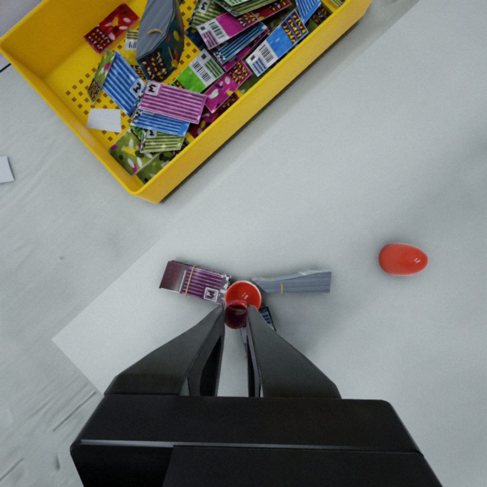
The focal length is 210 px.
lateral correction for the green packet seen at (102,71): left: 0.110 m
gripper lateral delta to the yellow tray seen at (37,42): left: 0.149 m
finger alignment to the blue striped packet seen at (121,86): left: 0.094 m and up: 0.149 m
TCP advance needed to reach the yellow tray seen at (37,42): 0.088 m
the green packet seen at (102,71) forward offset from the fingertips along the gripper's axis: 0.097 m
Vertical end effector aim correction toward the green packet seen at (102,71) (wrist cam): up
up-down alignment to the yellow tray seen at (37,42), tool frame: up: 0.175 m
